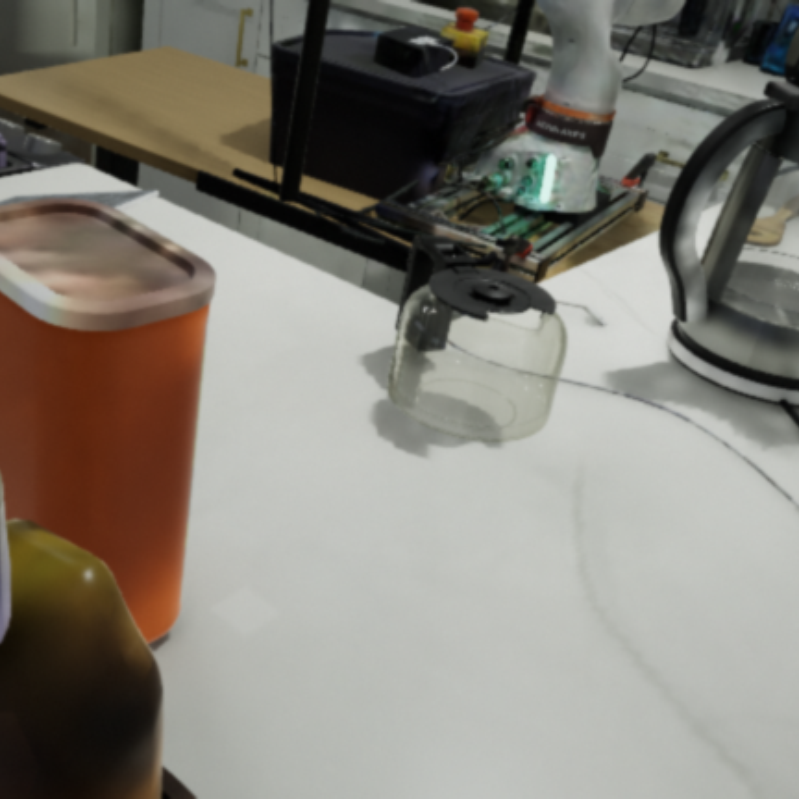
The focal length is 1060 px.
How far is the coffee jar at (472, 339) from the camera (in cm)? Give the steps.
True size ≈ 12.4 cm
Edges: (396, 325), (565, 358)
Apparent size = √((565 − 396)² + (358 − 325)²) = 172 px
Depth = focal length × true size / apparent size = 1060 × 12.4 / 172 = 76.4 cm
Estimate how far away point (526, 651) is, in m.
0.590
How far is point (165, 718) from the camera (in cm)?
52.0
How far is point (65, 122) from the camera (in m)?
1.928
